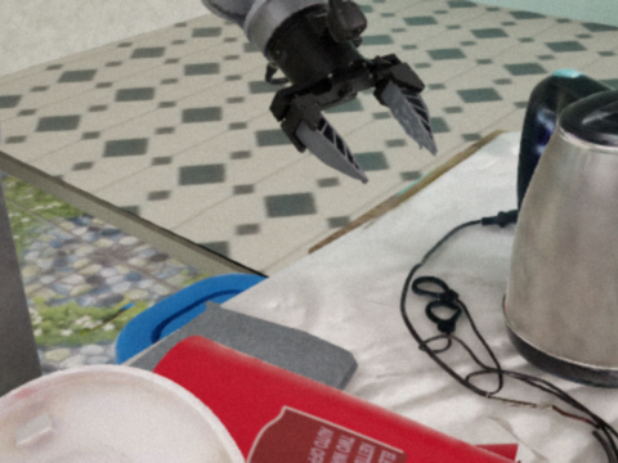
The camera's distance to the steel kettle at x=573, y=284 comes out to 74 cm.
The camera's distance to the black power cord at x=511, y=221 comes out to 101 cm.
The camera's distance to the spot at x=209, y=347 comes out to 58 cm.
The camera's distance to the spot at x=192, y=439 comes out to 38 cm.
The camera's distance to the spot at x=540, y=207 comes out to 75 cm.
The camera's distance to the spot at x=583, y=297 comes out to 74 cm.
